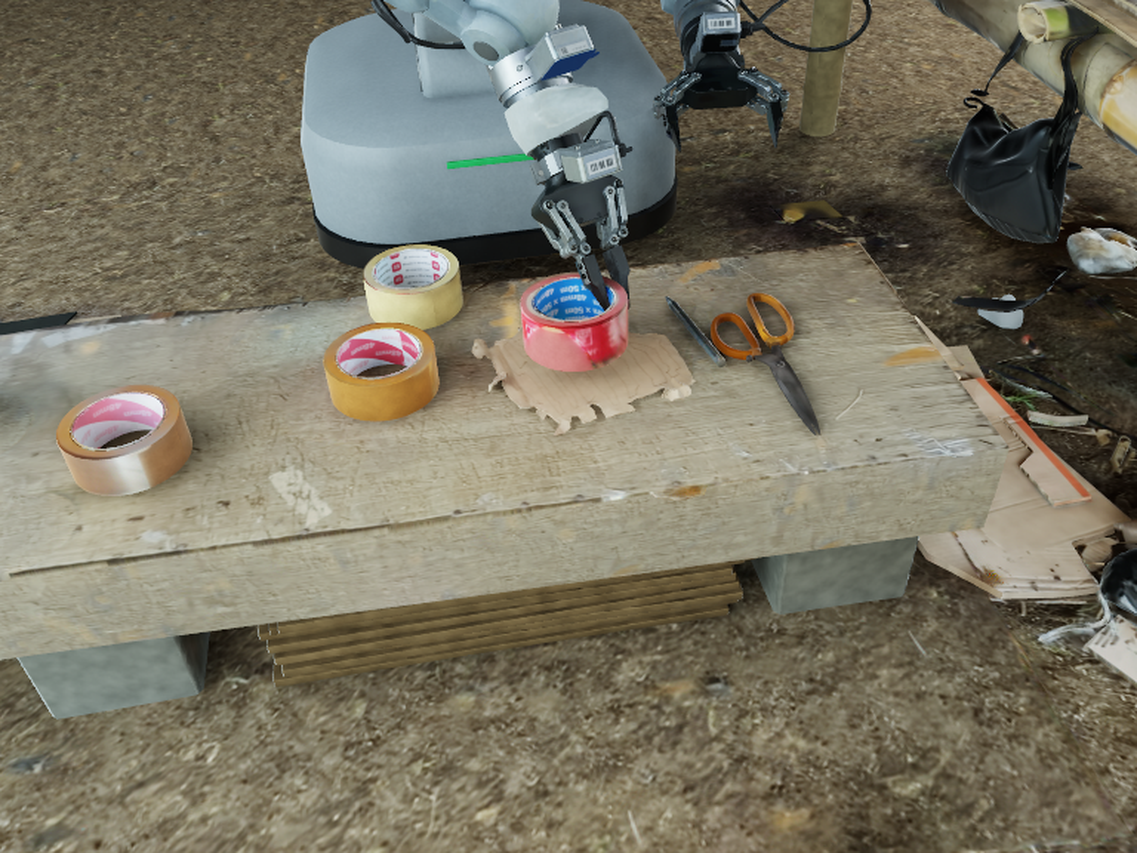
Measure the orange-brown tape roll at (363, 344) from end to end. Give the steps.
Physical size ≈ 10.2 cm
Endpoints: (328, 383), (436, 359)
Size in pixels = √((436 - 328)² + (383 - 359)²) = 111 px
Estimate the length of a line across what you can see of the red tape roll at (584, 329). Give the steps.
Physical size ≈ 9.8 cm
Endpoints: (522, 322), (627, 322)
Size in pixels = 627 - 522 = 105 px
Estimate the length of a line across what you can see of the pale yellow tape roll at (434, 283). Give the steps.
Physical size ≈ 9.9 cm
Endpoints: (365, 295), (460, 280)
Size in pixels = √((460 - 365)² + (295 - 280)²) = 96 px
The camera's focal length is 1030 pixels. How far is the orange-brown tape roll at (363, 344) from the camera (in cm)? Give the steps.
Distance = focal length · physical size / size in pixels = 1030 · 10.2 / 111 = 94.6 cm
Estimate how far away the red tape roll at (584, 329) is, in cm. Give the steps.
Distance = focal length · physical size / size in pixels = 1030 · 9.8 / 105 = 96.1 cm
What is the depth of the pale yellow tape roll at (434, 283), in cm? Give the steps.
Distance = focal length · physical size / size in pixels = 1030 · 9.9 / 96 = 106.2 cm
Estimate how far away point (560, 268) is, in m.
1.665
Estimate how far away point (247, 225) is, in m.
1.822
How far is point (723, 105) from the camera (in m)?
1.148
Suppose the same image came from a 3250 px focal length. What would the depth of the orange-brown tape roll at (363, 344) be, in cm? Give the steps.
Distance = focal length · physical size / size in pixels = 3250 · 10.2 / 111 = 298.6 cm
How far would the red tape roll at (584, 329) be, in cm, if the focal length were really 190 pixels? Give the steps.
Distance = focal length · physical size / size in pixels = 190 · 9.8 / 105 = 17.7 cm
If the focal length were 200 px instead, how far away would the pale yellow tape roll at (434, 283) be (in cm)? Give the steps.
Distance = focal length · physical size / size in pixels = 200 · 9.9 / 96 = 20.6 cm
